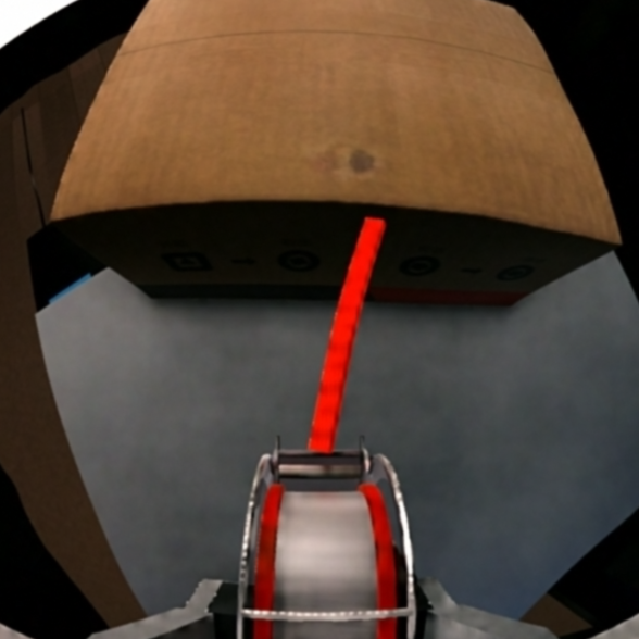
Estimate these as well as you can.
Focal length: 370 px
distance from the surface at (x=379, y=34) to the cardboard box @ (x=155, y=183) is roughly 15cm
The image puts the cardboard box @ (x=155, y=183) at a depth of 14cm.
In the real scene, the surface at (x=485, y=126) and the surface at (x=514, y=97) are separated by 4cm, point to point.
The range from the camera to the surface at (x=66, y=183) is 14cm.
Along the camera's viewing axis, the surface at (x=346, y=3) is 18cm out.
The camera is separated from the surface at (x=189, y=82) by 15cm.
